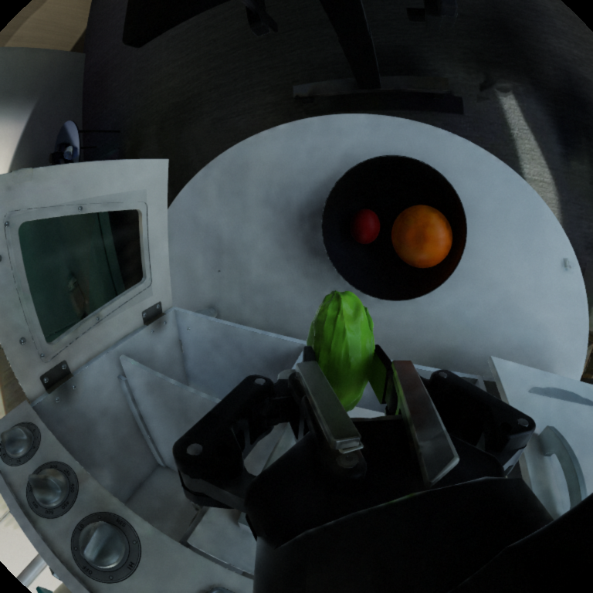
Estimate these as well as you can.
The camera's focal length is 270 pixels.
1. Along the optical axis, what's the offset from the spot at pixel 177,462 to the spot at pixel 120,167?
~203 millimeters
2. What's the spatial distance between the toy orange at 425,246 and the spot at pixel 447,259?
~48 millimeters
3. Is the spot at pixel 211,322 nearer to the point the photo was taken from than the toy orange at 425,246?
no
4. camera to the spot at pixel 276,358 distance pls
~400 millimeters
